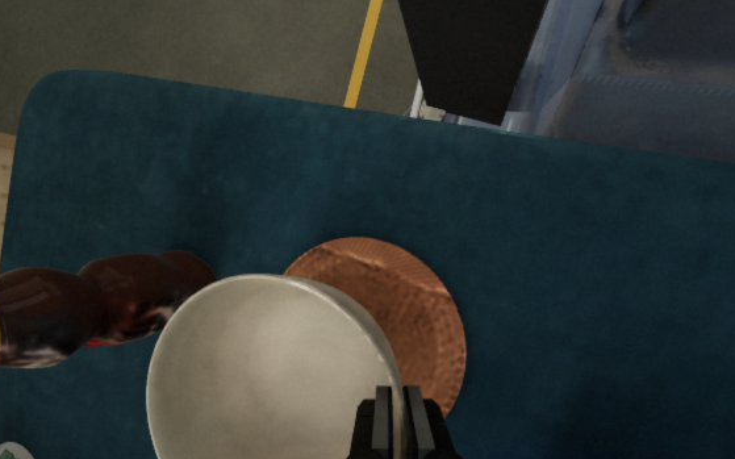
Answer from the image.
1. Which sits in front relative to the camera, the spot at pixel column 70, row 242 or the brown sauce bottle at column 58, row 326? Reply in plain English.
Of the spot at pixel column 70, row 242 and the brown sauce bottle at column 58, row 326, the shallower in depth is the brown sauce bottle at column 58, row 326.
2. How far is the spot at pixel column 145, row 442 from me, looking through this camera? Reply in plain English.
Measured from the camera, the spot at pixel column 145, row 442 is 277 millimetres away.
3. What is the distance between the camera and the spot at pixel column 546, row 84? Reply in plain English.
The spot at pixel column 546, row 84 is at a depth of 467 millimetres.
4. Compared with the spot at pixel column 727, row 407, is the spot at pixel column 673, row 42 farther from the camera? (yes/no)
yes
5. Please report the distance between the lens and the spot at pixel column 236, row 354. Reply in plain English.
As far as I can tell, the spot at pixel column 236, row 354 is 163 millimetres from the camera.
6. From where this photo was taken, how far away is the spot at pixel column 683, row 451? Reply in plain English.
The spot at pixel column 683, row 451 is at a depth of 143 millimetres.
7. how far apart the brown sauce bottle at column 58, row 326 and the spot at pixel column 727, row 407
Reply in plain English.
The brown sauce bottle at column 58, row 326 and the spot at pixel column 727, row 407 sit about 364 millimetres from each other.
